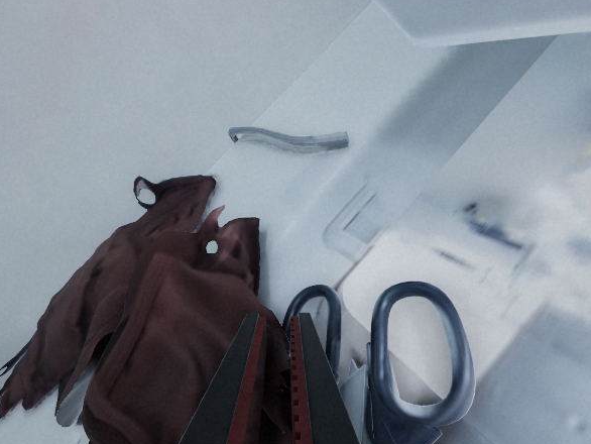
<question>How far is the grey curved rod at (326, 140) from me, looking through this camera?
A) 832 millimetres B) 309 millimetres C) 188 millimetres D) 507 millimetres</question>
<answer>C</answer>
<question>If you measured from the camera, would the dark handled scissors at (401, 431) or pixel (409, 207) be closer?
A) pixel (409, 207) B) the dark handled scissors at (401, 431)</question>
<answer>B</answer>
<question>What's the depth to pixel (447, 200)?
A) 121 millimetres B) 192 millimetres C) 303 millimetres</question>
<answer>A</answer>
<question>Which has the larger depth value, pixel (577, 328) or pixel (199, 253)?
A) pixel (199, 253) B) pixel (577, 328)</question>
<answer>A</answer>
